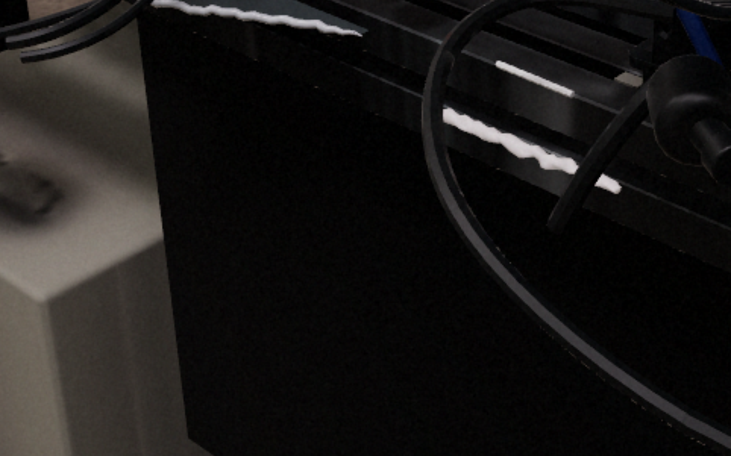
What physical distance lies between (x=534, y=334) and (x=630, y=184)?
0.113m

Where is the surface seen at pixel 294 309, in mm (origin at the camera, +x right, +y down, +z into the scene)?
(-30, 35, 749)

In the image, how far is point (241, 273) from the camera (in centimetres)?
76.8

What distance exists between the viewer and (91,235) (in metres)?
0.865

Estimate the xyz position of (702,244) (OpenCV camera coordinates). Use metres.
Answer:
(0.102, 0.005, 0.527)

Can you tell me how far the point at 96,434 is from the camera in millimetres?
880

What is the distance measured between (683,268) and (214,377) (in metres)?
0.316

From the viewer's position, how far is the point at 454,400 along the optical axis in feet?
2.268

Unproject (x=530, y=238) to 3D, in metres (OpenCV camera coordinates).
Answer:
(0.058, 0.004, 0.617)

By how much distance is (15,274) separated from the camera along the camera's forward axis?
0.838m

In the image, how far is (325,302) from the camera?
729mm

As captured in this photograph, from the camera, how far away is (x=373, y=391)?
2.397 feet

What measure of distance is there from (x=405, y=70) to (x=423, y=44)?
3.2 centimetres

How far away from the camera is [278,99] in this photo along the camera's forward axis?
693mm

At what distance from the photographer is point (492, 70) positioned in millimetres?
563

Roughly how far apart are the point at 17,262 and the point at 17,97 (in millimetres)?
177

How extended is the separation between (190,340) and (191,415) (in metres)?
0.050
